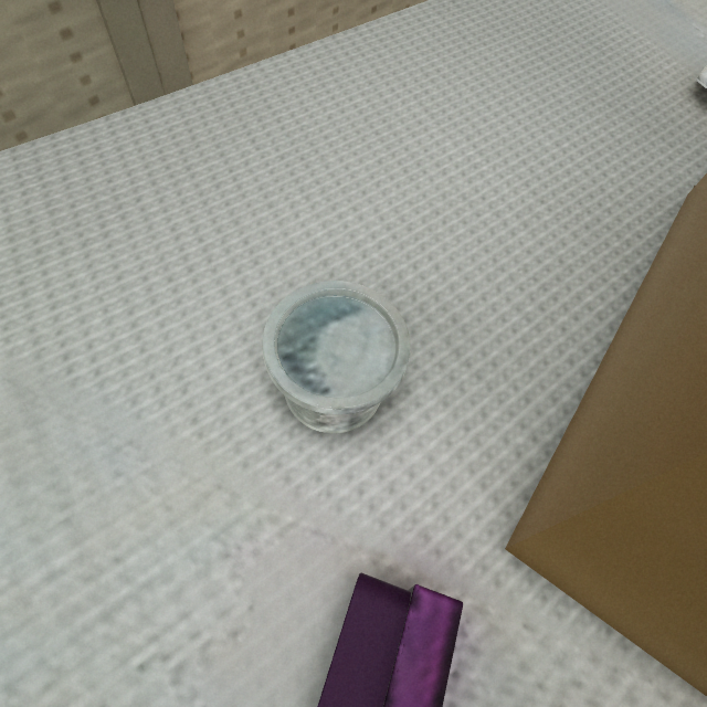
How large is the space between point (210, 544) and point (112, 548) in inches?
1.47

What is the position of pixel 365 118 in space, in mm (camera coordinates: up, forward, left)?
(159, 316, -8)

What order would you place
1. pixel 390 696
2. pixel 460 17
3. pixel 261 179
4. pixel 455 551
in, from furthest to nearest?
pixel 460 17 > pixel 261 179 > pixel 455 551 > pixel 390 696

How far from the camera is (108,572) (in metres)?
0.176

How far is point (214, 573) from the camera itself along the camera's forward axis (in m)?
0.179

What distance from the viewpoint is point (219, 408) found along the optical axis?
8.29 inches

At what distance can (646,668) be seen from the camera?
17.4 centimetres

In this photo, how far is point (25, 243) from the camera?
24.6 cm

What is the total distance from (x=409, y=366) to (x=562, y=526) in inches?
3.92

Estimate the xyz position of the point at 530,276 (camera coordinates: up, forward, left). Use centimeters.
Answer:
(4.3, 26.0, -9.9)

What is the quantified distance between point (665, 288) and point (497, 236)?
0.309 ft

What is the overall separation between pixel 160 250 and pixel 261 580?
174mm

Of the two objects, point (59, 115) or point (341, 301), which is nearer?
point (341, 301)

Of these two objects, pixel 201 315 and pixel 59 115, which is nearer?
pixel 201 315

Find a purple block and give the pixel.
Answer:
[377, 636]

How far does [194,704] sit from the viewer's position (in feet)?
0.523

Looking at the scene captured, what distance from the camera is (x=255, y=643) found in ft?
0.554

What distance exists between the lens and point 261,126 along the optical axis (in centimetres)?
30.4
